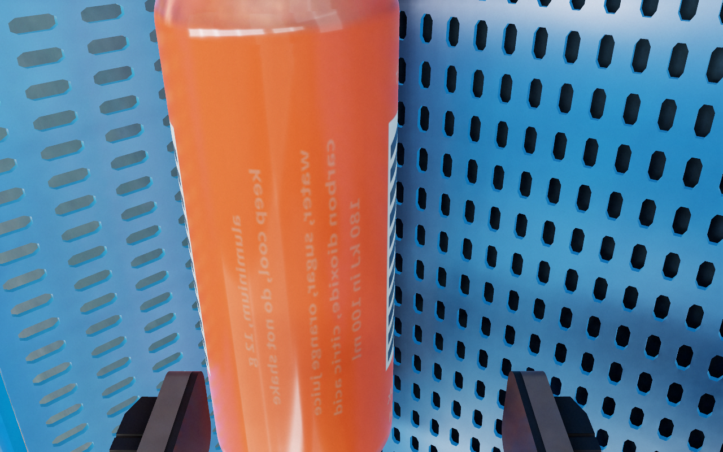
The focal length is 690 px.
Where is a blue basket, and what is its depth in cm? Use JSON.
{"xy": [548, 68], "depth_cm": 16.1}
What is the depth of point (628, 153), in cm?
16.4
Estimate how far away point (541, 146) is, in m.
0.17
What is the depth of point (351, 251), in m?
0.17
